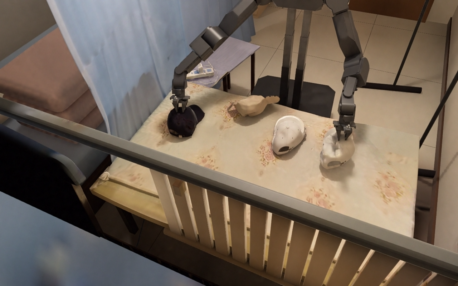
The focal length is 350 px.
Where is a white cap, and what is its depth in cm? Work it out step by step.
Pixel: (335, 152)
Edges: (322, 145), (352, 156)
Size in pixels = √((352 − 322)² + (156 − 145)²) = 32 px
Actual size ≈ 15.6 cm
Distance from the camera = focal length × actual size ÷ size in pixels = 350 × 15.6 ÷ 32 = 170.6 cm
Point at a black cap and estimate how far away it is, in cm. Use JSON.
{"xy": [189, 119], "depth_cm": 194.8}
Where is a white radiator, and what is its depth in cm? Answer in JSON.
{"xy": [279, 228], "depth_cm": 120.5}
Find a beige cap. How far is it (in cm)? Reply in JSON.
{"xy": [257, 105], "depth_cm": 198.2}
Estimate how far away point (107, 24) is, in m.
1.50
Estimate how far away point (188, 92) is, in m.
2.26
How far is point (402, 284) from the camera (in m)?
1.11
